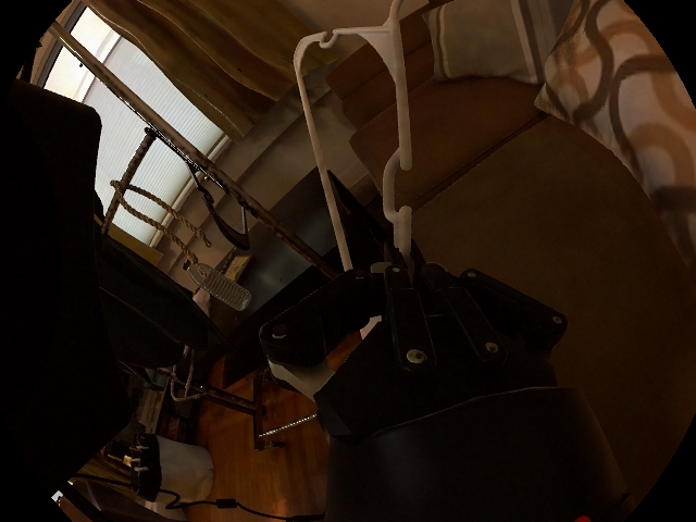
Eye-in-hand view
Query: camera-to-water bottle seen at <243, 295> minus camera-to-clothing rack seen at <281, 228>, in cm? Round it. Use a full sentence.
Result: Measured from the camera, the water bottle seen at <243, 295> sits behind the clothing rack seen at <281, 228> by 18 centimetres.
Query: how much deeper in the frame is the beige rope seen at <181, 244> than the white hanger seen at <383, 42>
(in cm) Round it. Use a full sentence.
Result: Seen from the camera, the beige rope seen at <181, 244> lies further off than the white hanger seen at <383, 42> by about 27 centimetres.
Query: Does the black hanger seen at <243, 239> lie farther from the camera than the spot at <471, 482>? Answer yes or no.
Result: yes
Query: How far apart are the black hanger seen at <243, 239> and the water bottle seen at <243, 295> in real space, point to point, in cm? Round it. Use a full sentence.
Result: The vector from the black hanger seen at <243, 239> to the water bottle seen at <243, 295> has a length of 39 centimetres.
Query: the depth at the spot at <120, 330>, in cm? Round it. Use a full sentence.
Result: In this image, the depth of the spot at <120, 330> is roughly 44 centimetres.
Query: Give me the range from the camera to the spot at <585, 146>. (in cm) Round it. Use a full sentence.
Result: The spot at <585, 146> appears at a camera distance of 26 centimetres.
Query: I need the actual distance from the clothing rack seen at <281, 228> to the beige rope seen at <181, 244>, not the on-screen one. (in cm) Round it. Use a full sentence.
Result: The 3D distance between the clothing rack seen at <281, 228> and the beige rope seen at <181, 244> comes to 19 centimetres.
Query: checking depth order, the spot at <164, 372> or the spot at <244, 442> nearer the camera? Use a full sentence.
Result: Of the spot at <164, 372> and the spot at <244, 442>, the one in front from the camera's view is the spot at <164, 372>.
